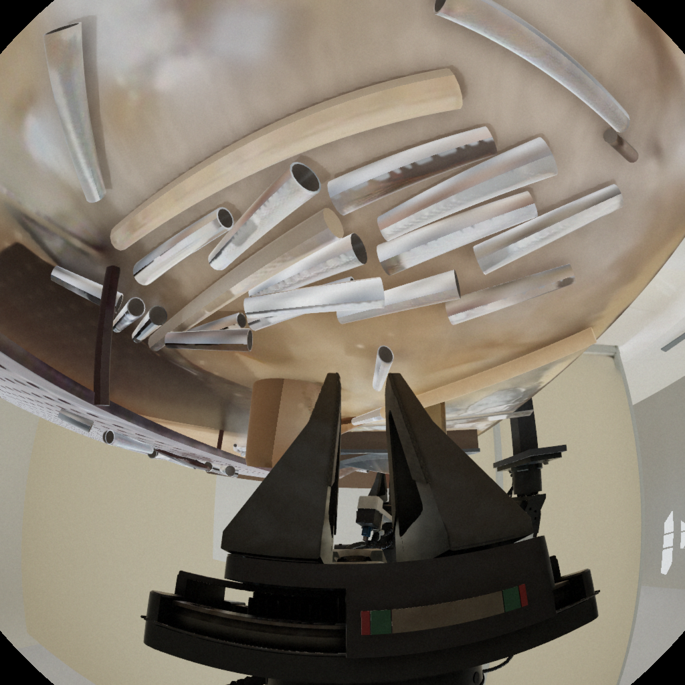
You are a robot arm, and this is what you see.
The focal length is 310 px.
From this vantage point, how far off is the point at x=70, y=386? Answer: 6.4 cm or so.
Let me know the depth of the point at x=289, y=436. Answer: Somewhere near 15.5 cm.
So is the silver metal tube at x=378, y=378 further from the camera than 30 cm, would you say? Reply YES or NO. Answer: NO
Depth of the point at x=253, y=463 minus depth of the long wooden rod at x=342, y=120? Answer: Approximately 10.9 cm.
